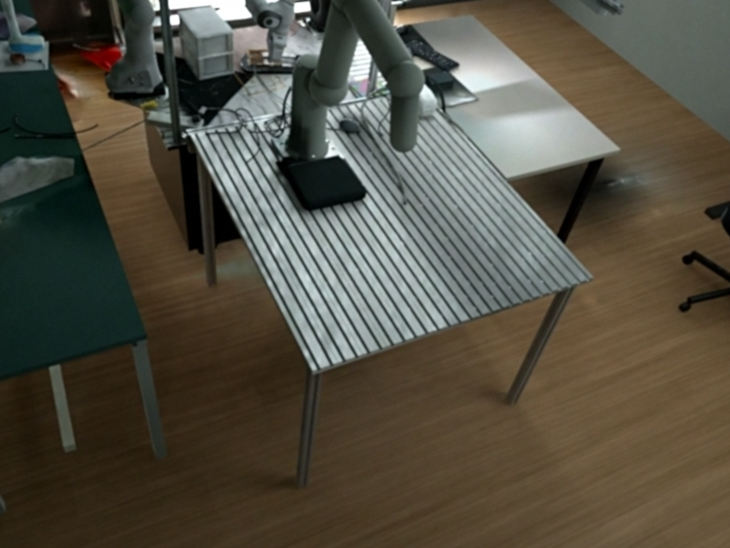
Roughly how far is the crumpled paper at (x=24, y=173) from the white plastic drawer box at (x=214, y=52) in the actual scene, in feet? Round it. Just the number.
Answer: 3
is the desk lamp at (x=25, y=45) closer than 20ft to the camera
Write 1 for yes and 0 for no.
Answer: 1
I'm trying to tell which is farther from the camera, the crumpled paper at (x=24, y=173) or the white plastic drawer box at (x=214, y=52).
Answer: white plastic drawer box
